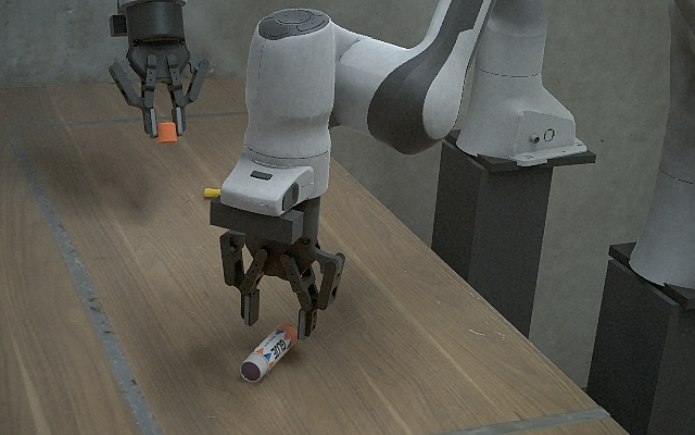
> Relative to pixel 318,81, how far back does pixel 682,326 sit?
37.5 centimeters
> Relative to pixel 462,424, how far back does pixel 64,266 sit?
27.2 centimeters
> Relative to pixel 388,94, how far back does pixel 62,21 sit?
100.1 centimeters
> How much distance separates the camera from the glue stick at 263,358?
121.0 centimeters
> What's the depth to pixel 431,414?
117.5 centimeters
